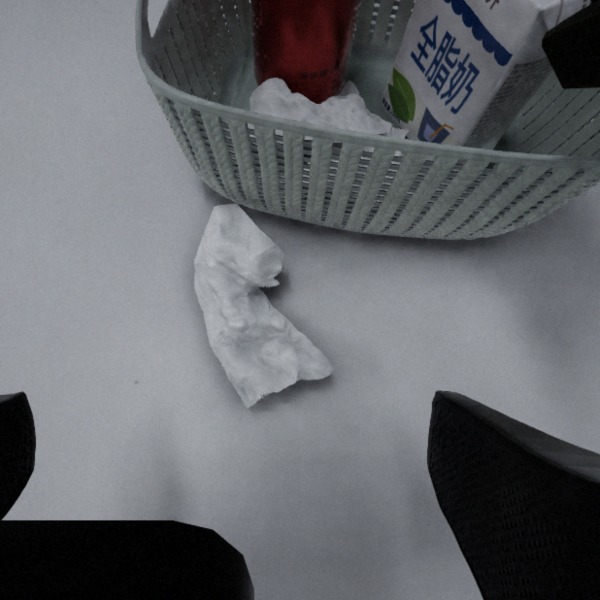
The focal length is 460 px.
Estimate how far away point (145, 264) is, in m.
0.252
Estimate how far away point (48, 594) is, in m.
0.023
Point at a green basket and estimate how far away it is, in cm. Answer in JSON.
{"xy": [530, 185], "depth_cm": 18.5}
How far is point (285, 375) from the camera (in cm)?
21.0
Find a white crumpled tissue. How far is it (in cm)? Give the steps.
Position in the image: (234, 330)
Edges: (210, 217), (285, 388)
Size in the image = √((285 - 210)² + (388 - 217)²) = 187 px
Physical size ≈ 9.1 cm
Distance = focal length · physical size / size in the image = 460 · 9.1 / 187 = 22.4 cm
